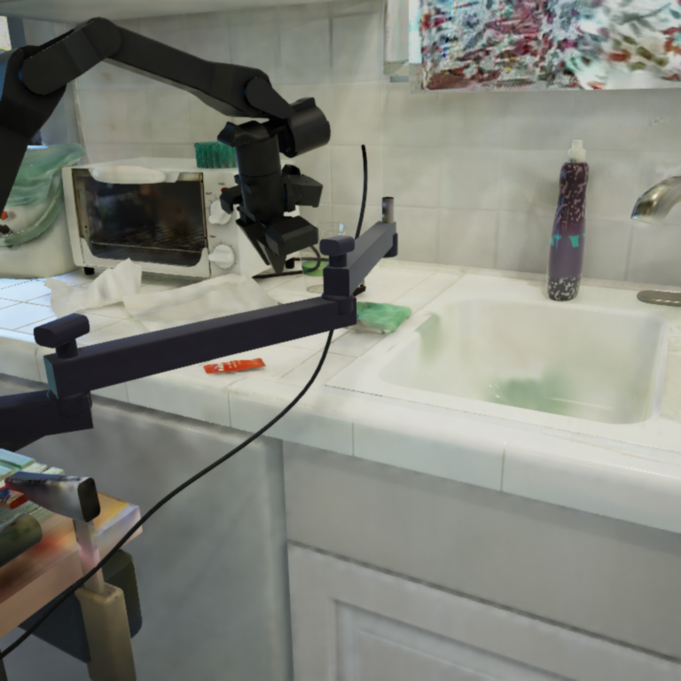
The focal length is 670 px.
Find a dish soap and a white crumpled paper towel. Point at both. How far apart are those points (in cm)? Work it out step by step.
Dish soap: pixel (569, 190), depth ≈ 101.8 cm
White crumpled paper towel: pixel (102, 292), depth ≈ 108.2 cm
Gap in the image plane ≈ 75.0 cm
Depth gap = 108.2 - 101.8 = 6.4 cm
Total distance = √(gap in the image plane² + depth gap²) = √(75.0² + 6.4²) = 75.3 cm
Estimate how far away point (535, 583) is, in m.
0.68
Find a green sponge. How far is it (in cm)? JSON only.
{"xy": [394, 316], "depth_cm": 96.7}
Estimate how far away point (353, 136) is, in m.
1.26
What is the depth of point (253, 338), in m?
0.51
